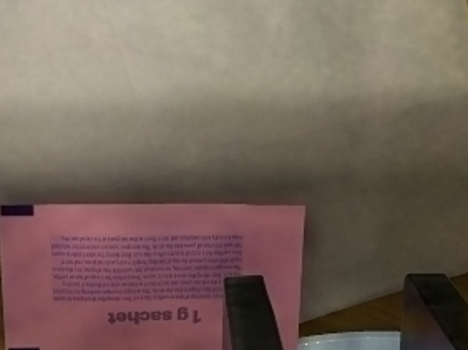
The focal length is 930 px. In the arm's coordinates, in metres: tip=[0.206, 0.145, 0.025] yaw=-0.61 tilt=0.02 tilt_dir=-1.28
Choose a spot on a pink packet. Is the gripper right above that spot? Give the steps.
Pink packet: pixel (146, 291)
Going straight down, the gripper lands at: (306, 261)
Offset right in the image ≈ -0.033 m
Offset up in the image ≈ -0.005 m
Image right, in the arm's axes = (cos(yaw), sin(yaw)) = (cos(-0.61), sin(-0.61)) = (0.820, -0.573)
Image up, in the arm's axes = (-sin(yaw), cos(yaw)) = (0.573, 0.820)
Move = offset right × image right + offset up × image up = -0.033 × (0.820, -0.573) + (-0.005) × (0.573, 0.820) = (-0.030, 0.015) m
Target = tip + move = (0.206, 0.145) + (-0.030, 0.015) = (0.176, 0.160) m
Distance to move = √((-0.030)² + 0.015²) = 0.034 m
Lined up (within 0.02 m)? 0.034 ≥ 0.02, so no
